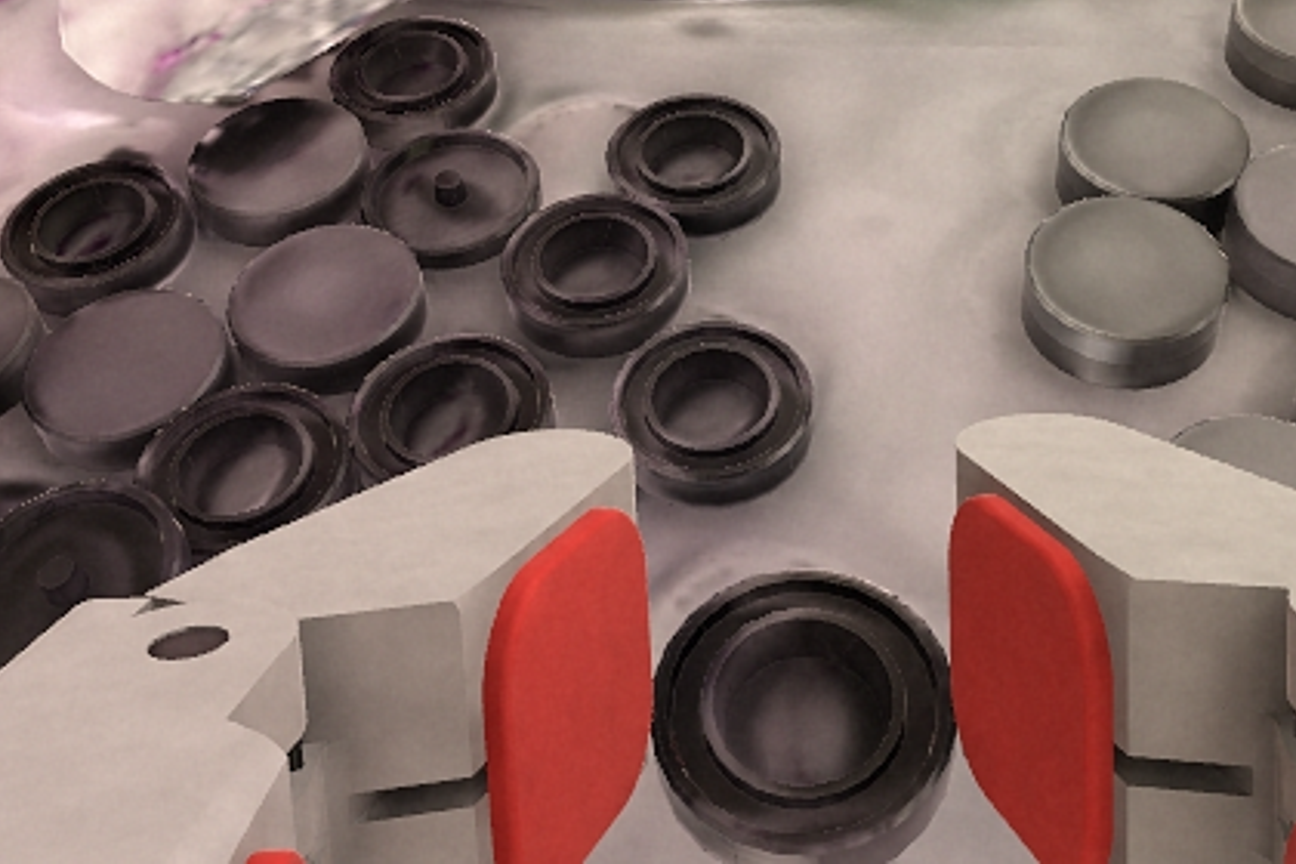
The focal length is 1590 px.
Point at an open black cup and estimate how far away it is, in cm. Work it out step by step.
Pixel: (692, 143)
Edges: (629, 116), (771, 206)
Span in pixels = sqrt((771 - 629)**2 + (206 - 116)**2) = 168 px
Actual span ~ 3.4 cm
Depth = focal length * actual span / span in pixels = 1590 * 3.4 / 168 = 32.2 cm
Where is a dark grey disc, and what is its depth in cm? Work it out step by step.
Pixel: (1100, 294)
Edges: (1022, 283), (1224, 303)
Span in pixels = sqrt((1224 - 1022)**2 + (303 - 283)**2) = 203 px
Actual span ~ 3.4 cm
Depth = focal length * actual span / span in pixels = 1590 * 3.4 / 203 = 26.6 cm
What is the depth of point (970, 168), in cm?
31.2
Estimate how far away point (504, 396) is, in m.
0.268
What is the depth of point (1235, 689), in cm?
13.0
